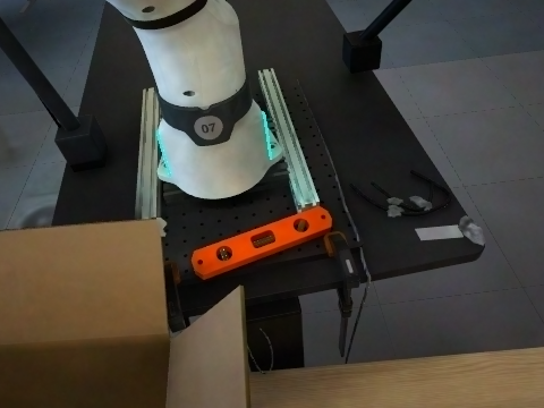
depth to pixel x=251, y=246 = 21.4 inches.
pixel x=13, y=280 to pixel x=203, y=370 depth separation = 2.6 inches.
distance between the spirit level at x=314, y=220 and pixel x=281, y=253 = 2.5 inches.
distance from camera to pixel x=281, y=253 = 22.3 inches.
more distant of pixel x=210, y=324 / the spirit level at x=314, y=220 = The spirit level at x=314, y=220.
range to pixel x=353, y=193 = 25.3 inches.
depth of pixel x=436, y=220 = 23.4 inches.
